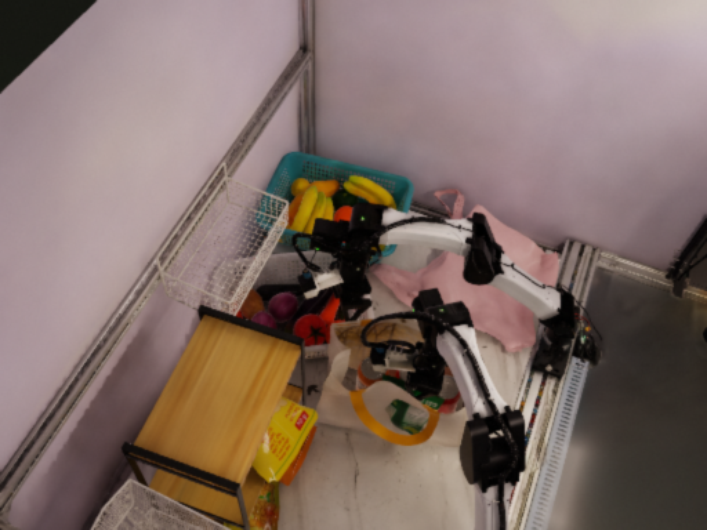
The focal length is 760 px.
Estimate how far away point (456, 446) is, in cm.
162.1
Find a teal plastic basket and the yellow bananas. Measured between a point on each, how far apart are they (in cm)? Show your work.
Teal plastic basket: pixel (296, 162), depth: about 197.5 cm
Yellow bananas: pixel (358, 185), depth: about 190.8 cm
Gap in the image plane: about 17.5 cm
Depth gap = 197.5 - 190.8 = 6.7 cm
Total distance = sqrt(gap in the image plane^2 + depth gap^2) = sqrt(17.5^2 + 6.7^2) = 18.7 cm
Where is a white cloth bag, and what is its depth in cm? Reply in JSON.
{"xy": [334, 395], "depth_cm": 155.4}
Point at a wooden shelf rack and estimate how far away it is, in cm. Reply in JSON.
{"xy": [202, 399], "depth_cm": 129.8}
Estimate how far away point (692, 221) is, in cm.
177.0
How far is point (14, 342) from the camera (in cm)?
108.9
